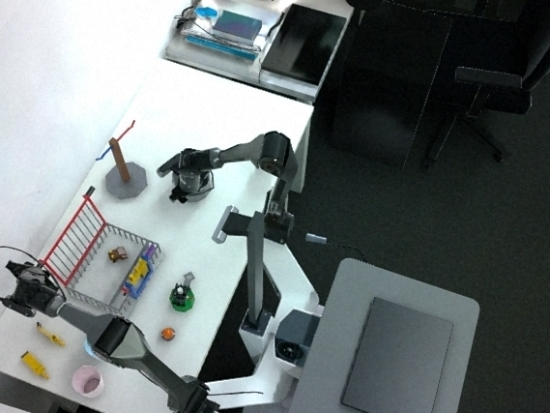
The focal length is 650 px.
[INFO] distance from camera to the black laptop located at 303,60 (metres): 2.36
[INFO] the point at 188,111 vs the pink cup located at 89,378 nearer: pink cup located at 89,378
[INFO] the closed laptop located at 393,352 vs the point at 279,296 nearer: closed laptop located at 393,352
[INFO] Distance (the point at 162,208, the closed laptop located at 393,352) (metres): 0.84
